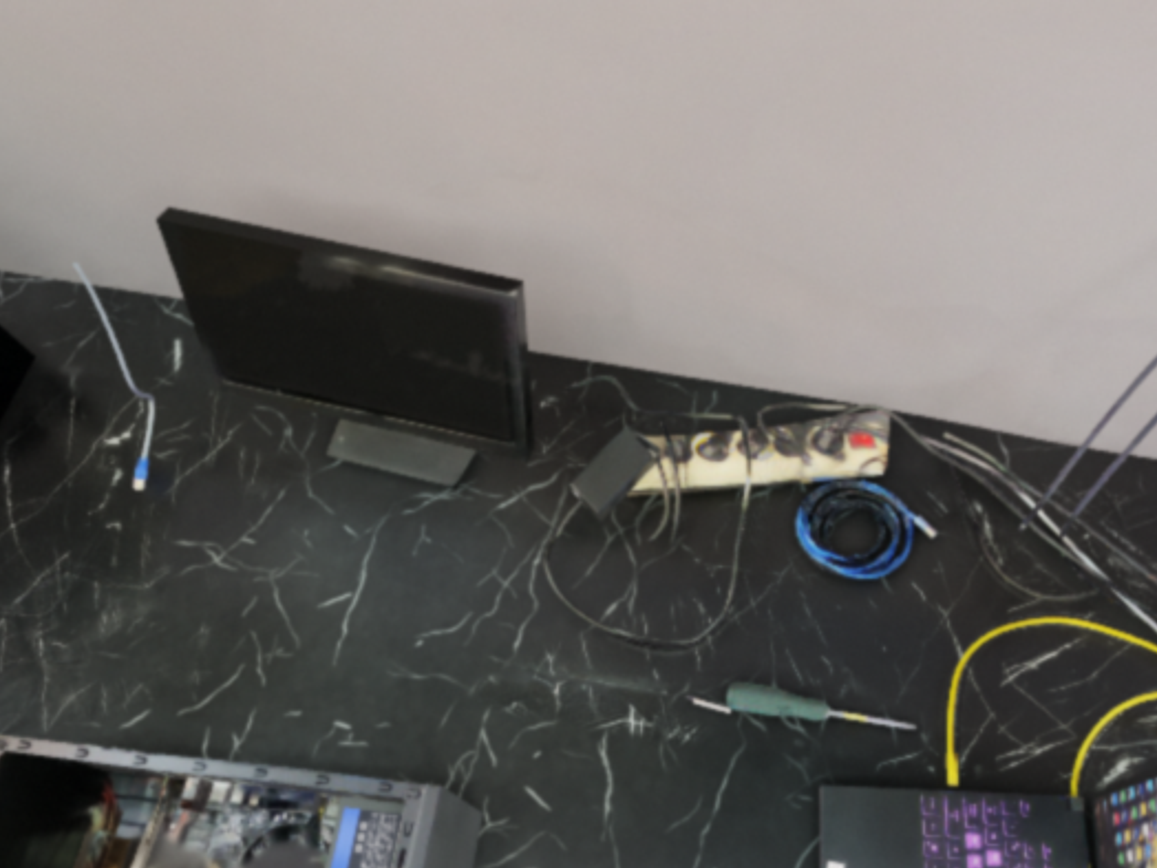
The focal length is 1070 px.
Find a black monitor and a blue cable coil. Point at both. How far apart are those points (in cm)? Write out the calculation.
Black monitor: pixel (405, 361), depth ≈ 109.4 cm
Blue cable coil: pixel (877, 513), depth ≈ 120.6 cm
Difference across the image ≈ 53.0 cm
Depth difference = 120.6 - 109.4 = 11.2 cm
Total distance = √(difference across the image² + depth difference²) = √(53.0² + 11.2²) = 54.2 cm
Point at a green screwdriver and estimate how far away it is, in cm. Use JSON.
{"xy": [769, 705], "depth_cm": 109.8}
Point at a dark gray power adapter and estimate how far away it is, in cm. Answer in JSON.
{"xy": [597, 475], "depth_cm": 118.8}
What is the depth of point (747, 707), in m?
1.102
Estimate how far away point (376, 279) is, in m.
1.024
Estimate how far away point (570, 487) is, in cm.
119.6
